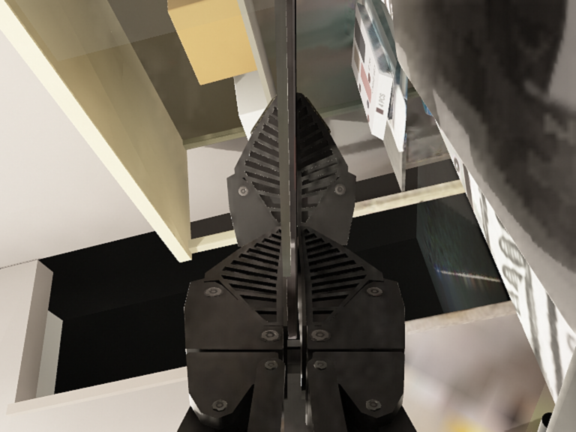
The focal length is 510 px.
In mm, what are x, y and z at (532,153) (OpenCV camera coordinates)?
(76, -20, 158)

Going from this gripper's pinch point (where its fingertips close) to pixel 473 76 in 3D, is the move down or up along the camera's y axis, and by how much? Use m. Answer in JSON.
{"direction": "up", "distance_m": 0.070}

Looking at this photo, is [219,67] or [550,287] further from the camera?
[219,67]

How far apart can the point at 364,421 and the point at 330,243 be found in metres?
0.08

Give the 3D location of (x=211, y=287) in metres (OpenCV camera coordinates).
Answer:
(-0.023, 0.021, 0.151)

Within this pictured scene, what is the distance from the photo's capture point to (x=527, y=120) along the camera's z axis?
0.16 meters

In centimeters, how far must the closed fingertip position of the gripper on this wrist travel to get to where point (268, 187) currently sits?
6.1

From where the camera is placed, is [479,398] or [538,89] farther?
[479,398]

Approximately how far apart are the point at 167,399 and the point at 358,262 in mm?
1780

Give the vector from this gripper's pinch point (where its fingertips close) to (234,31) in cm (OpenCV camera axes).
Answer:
(-11.7, -41.4, 89.5)

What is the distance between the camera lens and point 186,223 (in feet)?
5.12

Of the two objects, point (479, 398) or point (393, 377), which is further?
point (479, 398)

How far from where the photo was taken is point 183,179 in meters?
1.65

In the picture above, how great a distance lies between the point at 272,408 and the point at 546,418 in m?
0.12

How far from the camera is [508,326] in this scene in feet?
5.52

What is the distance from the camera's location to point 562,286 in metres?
0.16

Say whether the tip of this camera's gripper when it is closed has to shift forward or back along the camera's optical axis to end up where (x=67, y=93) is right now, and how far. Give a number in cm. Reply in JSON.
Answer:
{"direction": "forward", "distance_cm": 78.8}

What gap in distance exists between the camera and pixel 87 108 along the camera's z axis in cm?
103.9

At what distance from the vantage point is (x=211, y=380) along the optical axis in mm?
113

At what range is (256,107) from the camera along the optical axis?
4.231 ft

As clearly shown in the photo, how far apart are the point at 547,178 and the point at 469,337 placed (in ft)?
5.50

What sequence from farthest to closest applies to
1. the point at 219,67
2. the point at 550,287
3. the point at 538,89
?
the point at 219,67 → the point at 550,287 → the point at 538,89

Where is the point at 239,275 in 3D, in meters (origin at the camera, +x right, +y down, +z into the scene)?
(-0.015, 0.019, 0.158)

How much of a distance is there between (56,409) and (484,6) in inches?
80.46

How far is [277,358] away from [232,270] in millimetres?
47

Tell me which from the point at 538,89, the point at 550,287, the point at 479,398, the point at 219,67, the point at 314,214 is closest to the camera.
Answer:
the point at 538,89

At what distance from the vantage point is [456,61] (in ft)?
0.68
